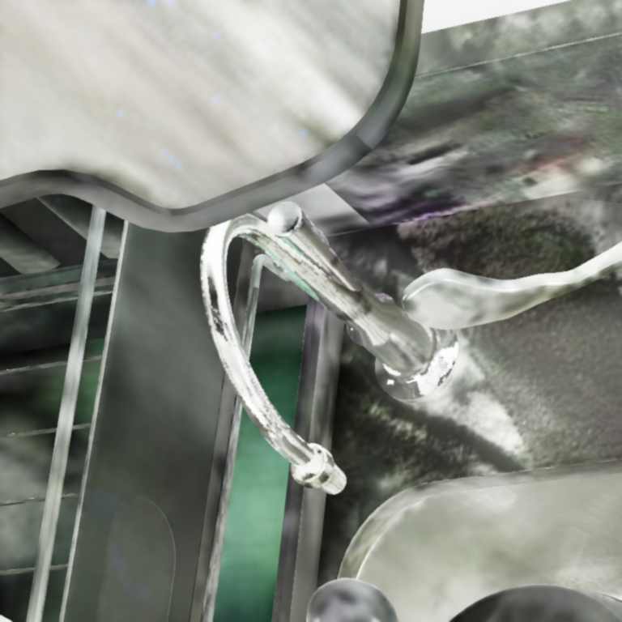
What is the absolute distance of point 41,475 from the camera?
1043 mm

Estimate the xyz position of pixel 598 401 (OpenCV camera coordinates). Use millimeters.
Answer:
(109, 34, 927)

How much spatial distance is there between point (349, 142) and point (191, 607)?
1.059ft

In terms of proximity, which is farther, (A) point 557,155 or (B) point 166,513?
(A) point 557,155

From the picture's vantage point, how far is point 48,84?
0.567 m

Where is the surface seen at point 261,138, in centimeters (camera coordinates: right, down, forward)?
(-1.2, -4.2, 59.2)

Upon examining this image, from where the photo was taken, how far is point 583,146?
3.087 feet

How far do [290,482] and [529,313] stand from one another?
0.119m

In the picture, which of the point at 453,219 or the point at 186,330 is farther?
the point at 453,219

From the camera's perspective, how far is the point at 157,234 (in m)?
0.892

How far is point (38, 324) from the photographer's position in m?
1.064

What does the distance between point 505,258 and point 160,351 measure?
0.546 ft

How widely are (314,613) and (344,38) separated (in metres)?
0.179

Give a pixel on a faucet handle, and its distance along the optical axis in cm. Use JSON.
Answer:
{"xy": [468, 298], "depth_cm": 87.2}

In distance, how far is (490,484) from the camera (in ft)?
3.112

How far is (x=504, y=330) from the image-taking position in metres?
0.964

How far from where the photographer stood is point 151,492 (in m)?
0.868
